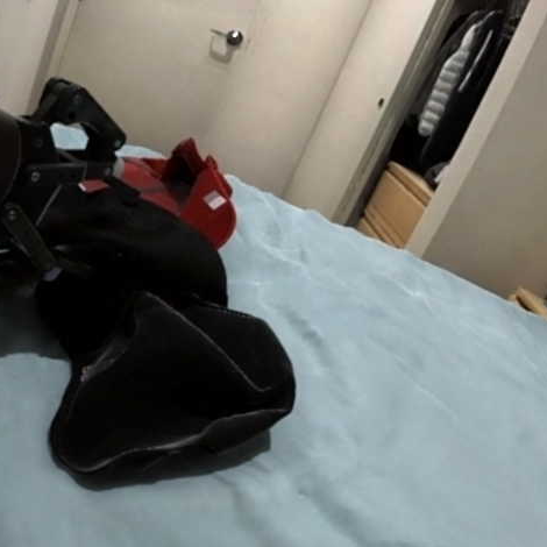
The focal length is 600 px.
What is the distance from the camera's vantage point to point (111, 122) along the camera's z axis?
345mm

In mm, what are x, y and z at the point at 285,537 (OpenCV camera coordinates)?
(11, 160, 344)

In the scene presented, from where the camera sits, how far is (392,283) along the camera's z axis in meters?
0.801

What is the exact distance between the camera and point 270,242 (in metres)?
0.782

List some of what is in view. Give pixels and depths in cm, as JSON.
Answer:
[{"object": "dark cap", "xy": [125, 334], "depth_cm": 40.8}]

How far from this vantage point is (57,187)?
1.116 ft

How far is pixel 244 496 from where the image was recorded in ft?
1.137

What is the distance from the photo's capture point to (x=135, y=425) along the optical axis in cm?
36.3

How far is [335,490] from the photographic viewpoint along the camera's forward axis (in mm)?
397

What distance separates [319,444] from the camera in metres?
0.453

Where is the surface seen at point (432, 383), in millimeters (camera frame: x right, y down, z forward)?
(175, 114, 635)
